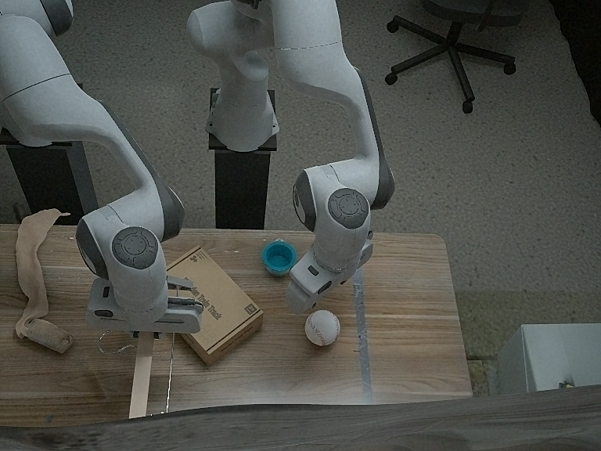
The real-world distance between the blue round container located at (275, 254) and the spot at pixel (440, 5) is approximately 1.61 m.
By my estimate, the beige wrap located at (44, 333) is 1.34 m from the camera.
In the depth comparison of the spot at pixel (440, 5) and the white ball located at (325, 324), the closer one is the white ball located at (325, 324).
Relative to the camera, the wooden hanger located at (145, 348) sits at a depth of 1.24 m.
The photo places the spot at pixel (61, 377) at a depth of 1.33 m.
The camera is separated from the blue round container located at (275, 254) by 1.53 m.
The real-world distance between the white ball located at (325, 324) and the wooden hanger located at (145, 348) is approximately 0.36 m.
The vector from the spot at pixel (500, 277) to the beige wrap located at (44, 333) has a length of 1.76 m.
